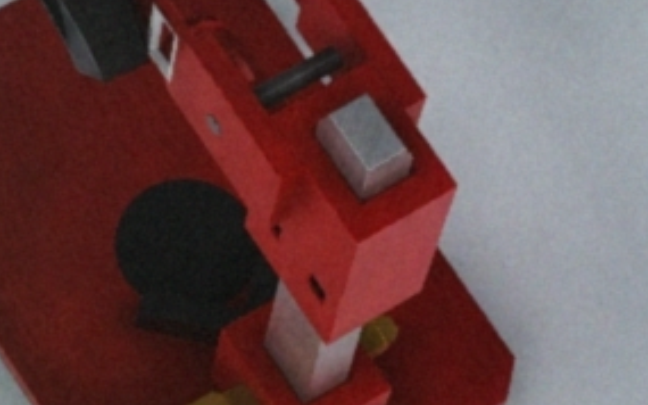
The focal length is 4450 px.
I want to know how far the grey metallic bar seen at (346, 144) is from the surface at (369, 73). -> A straight line from the grey metallic bar seen at (346, 144) to the surface at (369, 73) would be 2.6 cm long.
how far between the surface at (144, 255) and the surface at (208, 105) -> The estimated distance from the surface at (208, 105) to the surface at (144, 255) is 16.4 cm.
I'd like the distance from the camera to the grey metallic bar seen at (346, 144). -> The distance between the camera and the grey metallic bar seen at (346, 144) comes out to 104.4 cm.
What's the depth to the surface at (137, 21)? -> From the lens, the surface at (137, 21) is about 108.6 cm away.
Depth to the surface at (92, 226), please. -> The distance between the lens and the surface at (92, 226) is 123.1 cm.
How far is the surface at (178, 203) from where the picture was taken? -> The surface at (178, 203) sits 123.7 cm from the camera.
